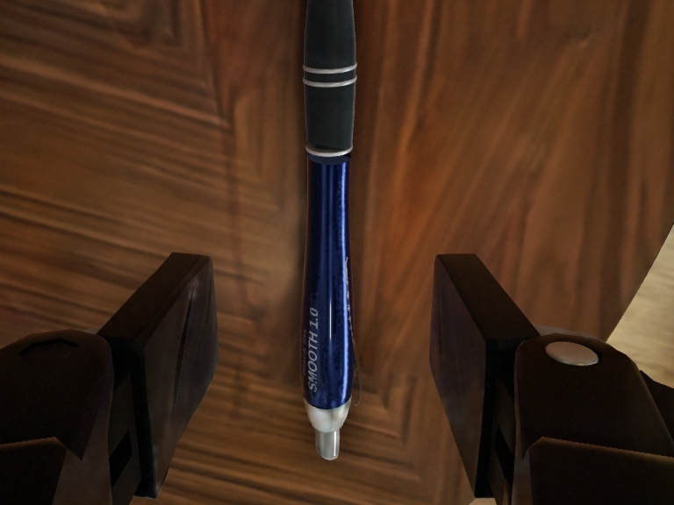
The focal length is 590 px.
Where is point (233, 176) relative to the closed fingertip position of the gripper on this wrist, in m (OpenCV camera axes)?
(-0.024, -0.030, 0.046)

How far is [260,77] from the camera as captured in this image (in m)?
0.15

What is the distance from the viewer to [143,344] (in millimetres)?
68

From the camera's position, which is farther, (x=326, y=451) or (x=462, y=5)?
(x=326, y=451)

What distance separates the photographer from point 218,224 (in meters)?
0.16

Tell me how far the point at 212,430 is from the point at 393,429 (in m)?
0.05

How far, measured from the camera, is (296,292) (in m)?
0.16

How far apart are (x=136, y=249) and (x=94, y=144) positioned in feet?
0.10

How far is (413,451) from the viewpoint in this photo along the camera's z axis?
179 millimetres

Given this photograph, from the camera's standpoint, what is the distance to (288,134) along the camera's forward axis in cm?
15.0

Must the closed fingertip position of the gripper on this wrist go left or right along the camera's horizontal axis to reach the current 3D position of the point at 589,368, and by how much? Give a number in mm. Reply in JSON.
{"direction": "right", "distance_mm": 27}

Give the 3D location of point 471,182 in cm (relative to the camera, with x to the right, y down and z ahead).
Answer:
(3.5, -1.8, 15.4)

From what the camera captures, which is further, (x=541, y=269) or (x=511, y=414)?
(x=541, y=269)

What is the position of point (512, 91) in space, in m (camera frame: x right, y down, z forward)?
(0.044, -0.040, 0.147)

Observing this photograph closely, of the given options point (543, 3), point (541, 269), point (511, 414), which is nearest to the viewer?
point (511, 414)

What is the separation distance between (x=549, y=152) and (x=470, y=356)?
0.09 meters

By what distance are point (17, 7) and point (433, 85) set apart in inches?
4.02

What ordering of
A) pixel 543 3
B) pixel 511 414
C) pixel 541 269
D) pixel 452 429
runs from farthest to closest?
1. pixel 541 269
2. pixel 543 3
3. pixel 452 429
4. pixel 511 414

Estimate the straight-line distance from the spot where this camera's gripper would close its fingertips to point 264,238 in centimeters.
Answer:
5.5

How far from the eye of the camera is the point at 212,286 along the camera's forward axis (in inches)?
4.05

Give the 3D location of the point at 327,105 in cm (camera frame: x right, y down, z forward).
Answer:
(-0.2, -3.4, 13.6)

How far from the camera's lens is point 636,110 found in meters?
0.15

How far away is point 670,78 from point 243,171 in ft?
0.36

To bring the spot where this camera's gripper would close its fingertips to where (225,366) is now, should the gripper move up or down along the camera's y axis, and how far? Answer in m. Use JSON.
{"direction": "down", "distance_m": 0.023}

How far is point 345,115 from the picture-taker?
0.14 metres

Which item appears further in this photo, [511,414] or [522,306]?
[522,306]
